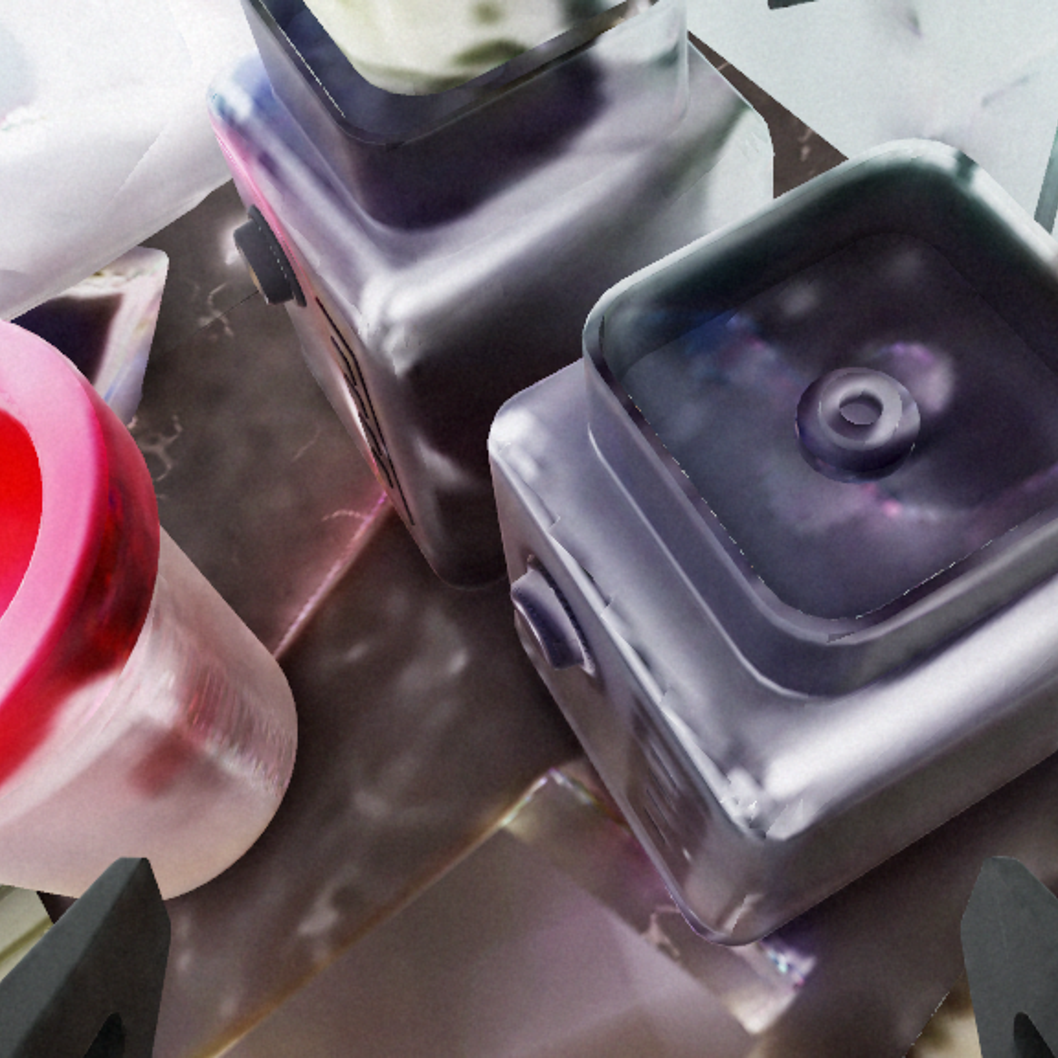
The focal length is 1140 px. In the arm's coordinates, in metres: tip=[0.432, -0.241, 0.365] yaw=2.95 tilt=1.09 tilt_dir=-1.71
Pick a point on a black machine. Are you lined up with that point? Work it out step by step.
Black machine: at (739, 641)
Going straight down, the gripper lands at: (643, 1011)
Gap right in the image ≈ 0.033 m
Gap up in the image ≈ 0.085 m
Image right, in the arm's axes = (cos(yaw), sin(yaw)) = (cos(2.95), sin(2.95)) = (-0.982, 0.190)
Image up, in the arm's axes = (-sin(yaw), cos(yaw)) = (-0.190, -0.982)
Move = gap right · image right + gap up · image up = 0.033 · (-0.982, 0.190) + 0.085 · (-0.190, -0.982) = (-0.049, -0.077) m
Target = tip + move = (0.432, -0.241) + (-0.049, -0.077) = (0.383, -0.318) m
Distance to move = √((-0.049)² + (-0.077)²) = 0.091 m
Lined up (within 0.02 m)? 0.091 ≥ 0.02, so no
